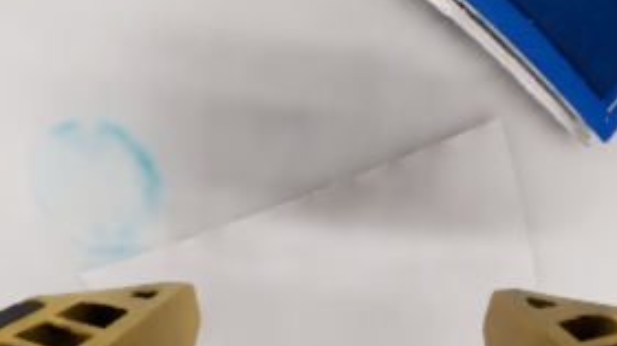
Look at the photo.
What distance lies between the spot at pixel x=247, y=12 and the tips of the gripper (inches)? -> 3
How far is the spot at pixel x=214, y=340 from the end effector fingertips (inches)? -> 3
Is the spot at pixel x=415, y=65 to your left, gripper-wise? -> no
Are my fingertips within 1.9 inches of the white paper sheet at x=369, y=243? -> yes
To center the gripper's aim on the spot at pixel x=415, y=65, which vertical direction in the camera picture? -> up
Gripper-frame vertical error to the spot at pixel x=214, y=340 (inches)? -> 2 down
